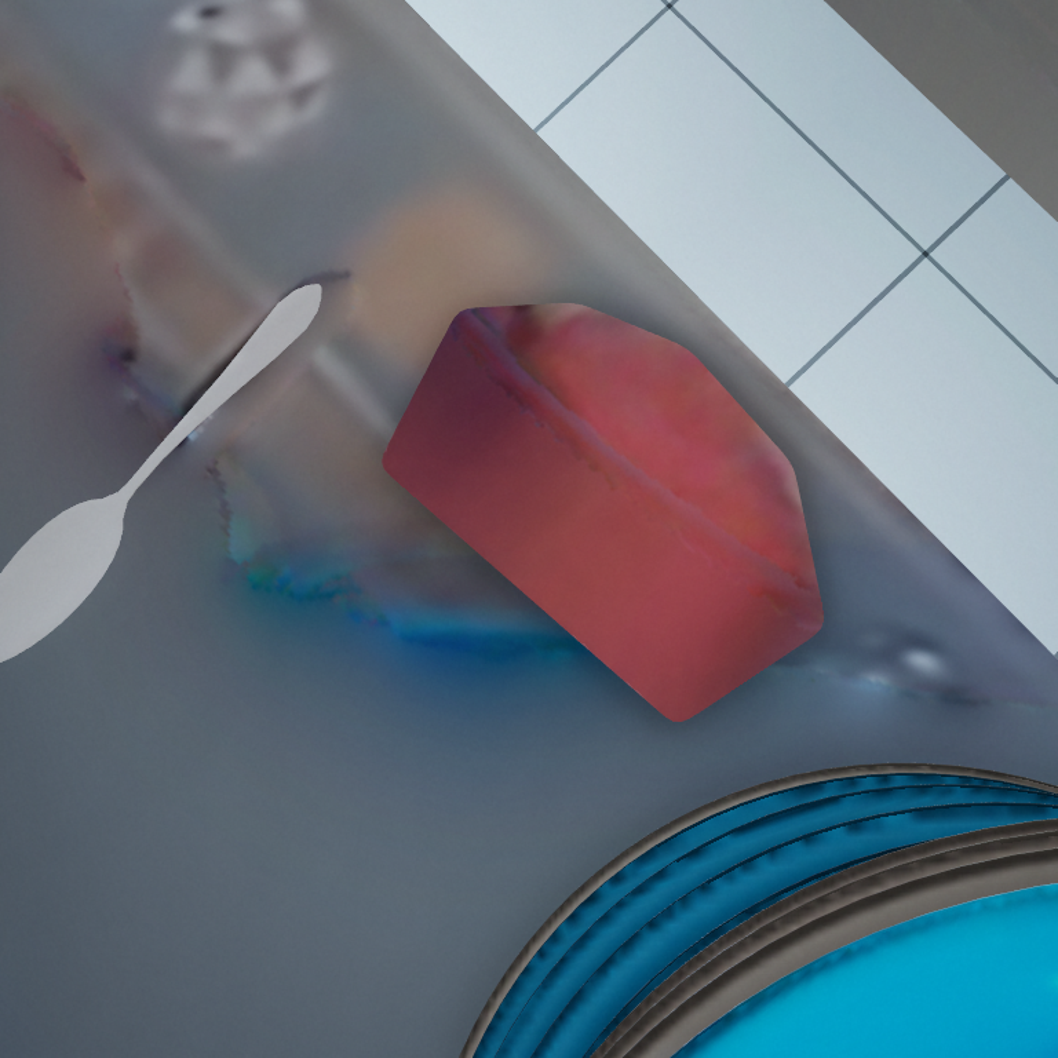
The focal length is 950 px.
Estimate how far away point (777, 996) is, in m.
0.148
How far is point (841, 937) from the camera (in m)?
0.155
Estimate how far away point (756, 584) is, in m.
0.264
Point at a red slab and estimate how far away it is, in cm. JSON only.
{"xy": [672, 571], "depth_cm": 26.2}
